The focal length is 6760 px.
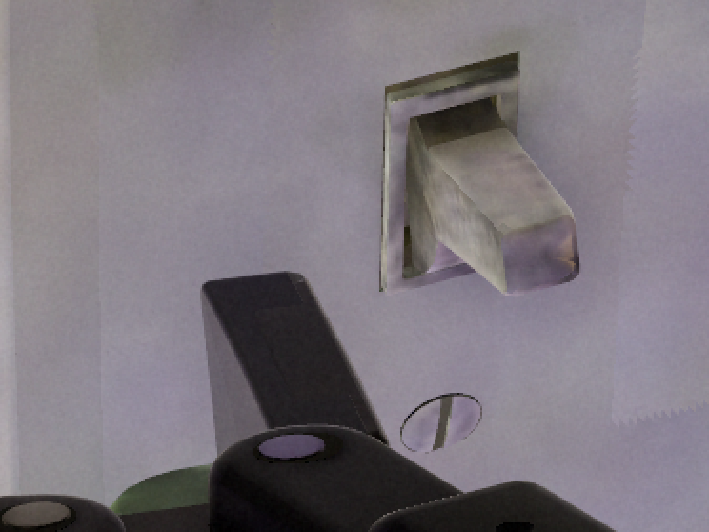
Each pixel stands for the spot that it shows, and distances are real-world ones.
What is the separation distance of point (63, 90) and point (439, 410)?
61 millimetres

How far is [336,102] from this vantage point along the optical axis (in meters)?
0.508

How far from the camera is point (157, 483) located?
0.452 metres

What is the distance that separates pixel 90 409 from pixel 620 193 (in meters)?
0.045

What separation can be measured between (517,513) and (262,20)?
0.091 meters

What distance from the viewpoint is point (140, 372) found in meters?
0.523

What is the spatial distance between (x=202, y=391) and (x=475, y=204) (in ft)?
0.107

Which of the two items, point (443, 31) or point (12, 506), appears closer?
point (12, 506)

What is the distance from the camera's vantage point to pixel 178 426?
1.739ft

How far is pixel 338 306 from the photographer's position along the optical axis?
1.731ft

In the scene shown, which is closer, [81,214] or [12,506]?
[12,506]

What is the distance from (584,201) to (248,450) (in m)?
0.094

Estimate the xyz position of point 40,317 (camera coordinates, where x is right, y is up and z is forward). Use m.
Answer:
(-0.024, -0.004, 0.512)

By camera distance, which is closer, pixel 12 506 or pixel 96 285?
pixel 12 506

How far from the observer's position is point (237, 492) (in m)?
0.434

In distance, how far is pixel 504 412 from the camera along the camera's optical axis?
546 millimetres

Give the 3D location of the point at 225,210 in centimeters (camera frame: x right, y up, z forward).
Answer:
(-1.0, 0.4, 51.3)

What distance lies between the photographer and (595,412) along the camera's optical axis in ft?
1.801

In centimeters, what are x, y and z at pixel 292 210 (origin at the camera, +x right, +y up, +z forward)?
(-0.5, 0.4, 51.6)

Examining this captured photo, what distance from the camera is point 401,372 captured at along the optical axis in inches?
21.14

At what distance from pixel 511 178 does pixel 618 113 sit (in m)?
0.015
